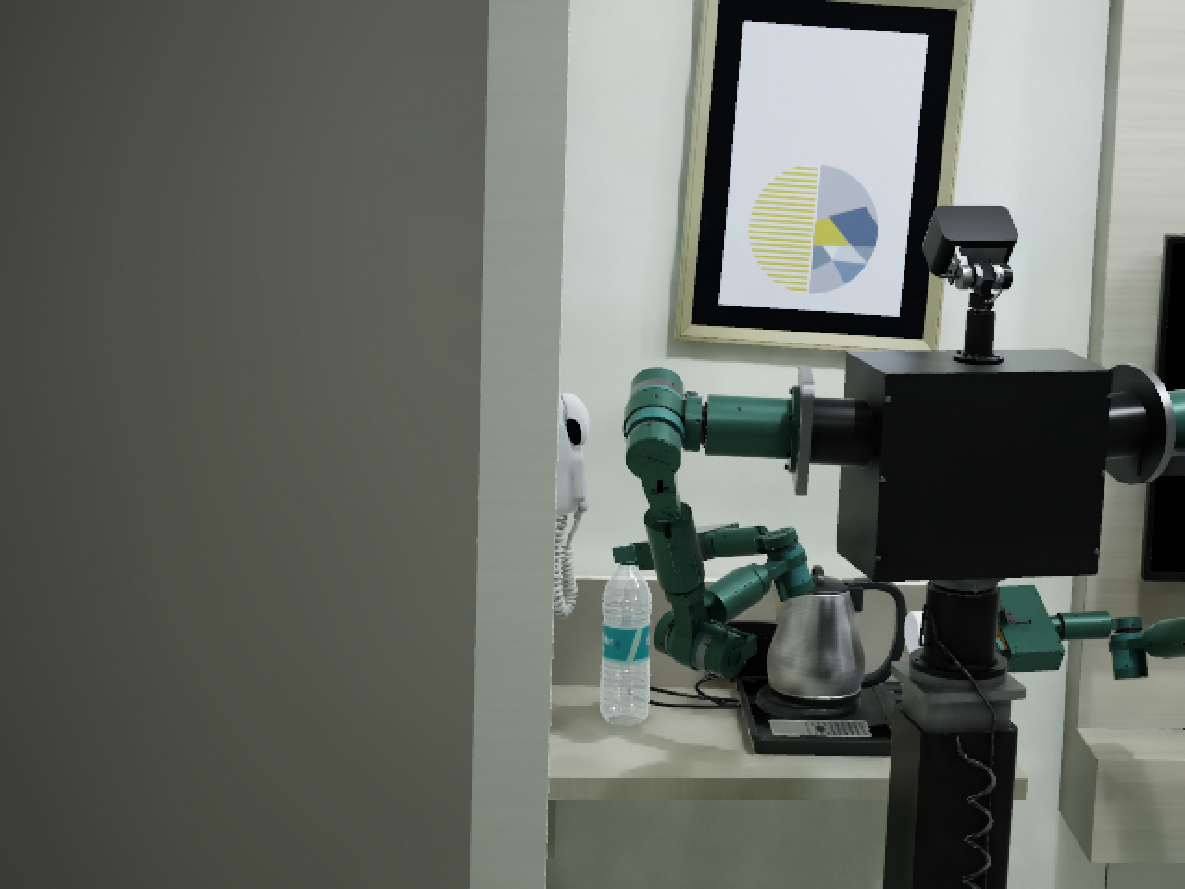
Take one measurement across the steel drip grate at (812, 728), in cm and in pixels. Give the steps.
Actual size ≈ 15.1 cm
Endpoints: (772, 728), (868, 728)
Size in the image = 868 - 772 = 96 px
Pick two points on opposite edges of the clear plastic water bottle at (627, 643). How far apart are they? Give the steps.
Actual size ≈ 7.4 cm
Endpoints: (602, 643), (649, 644)
Size in the image = sqrt((649 - 602)^2 + (644 - 643)^2) = 47 px
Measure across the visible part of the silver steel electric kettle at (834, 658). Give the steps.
Actual size ≈ 19.9 cm
Endpoints: (831, 705), (841, 579)
Size in the image = sqrt((841 - 831)^2 + (705 - 579)^2) = 126 px
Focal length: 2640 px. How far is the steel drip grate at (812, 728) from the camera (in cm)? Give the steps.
Depth = focal length * actual size / size in the image = 2640 * 15.1 / 96 = 415.2 cm
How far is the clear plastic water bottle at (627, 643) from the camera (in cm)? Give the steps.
Depth = focal length * actual size / size in the image = 2640 * 7.4 / 47 = 415.7 cm
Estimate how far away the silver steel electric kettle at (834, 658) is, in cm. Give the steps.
Depth = focal length * actual size / size in the image = 2640 * 19.9 / 126 = 417.0 cm
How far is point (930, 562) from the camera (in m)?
3.52
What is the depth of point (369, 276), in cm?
313.7
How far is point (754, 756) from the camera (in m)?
4.06
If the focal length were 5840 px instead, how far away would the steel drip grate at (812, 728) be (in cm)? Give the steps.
Depth = focal length * actual size / size in the image = 5840 * 15.1 / 96 = 918.6 cm
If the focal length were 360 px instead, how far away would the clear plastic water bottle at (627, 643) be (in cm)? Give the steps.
Depth = focal length * actual size / size in the image = 360 * 7.4 / 47 = 56.7 cm
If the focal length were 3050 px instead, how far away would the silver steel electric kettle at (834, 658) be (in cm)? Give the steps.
Depth = focal length * actual size / size in the image = 3050 * 19.9 / 126 = 481.7 cm
